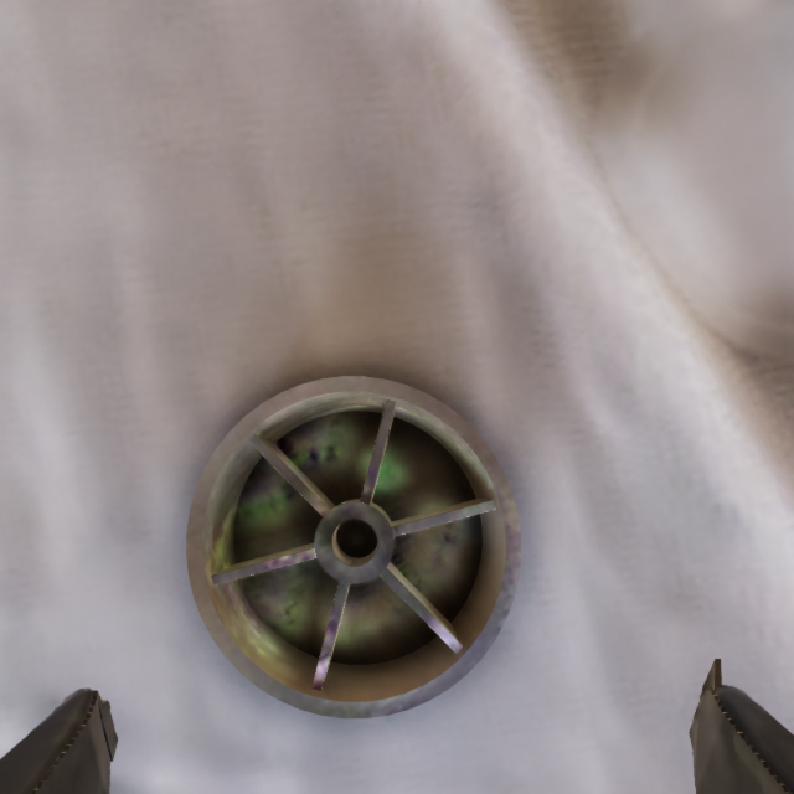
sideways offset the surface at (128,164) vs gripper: Left: 5.3cm.
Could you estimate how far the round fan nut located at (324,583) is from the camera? Roughly 13.0cm.
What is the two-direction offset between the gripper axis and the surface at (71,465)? Left: 6.1cm, up: 1.0cm.
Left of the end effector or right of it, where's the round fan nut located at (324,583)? Left.
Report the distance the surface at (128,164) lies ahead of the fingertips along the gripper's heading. Roughly 7.7cm.
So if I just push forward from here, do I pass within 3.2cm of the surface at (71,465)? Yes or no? No.
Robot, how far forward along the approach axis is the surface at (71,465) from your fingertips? Roughly 4.4cm.
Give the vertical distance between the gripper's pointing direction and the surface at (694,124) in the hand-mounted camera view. Up: 6.3cm.
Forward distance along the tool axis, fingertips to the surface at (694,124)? Roughly 8.5cm.
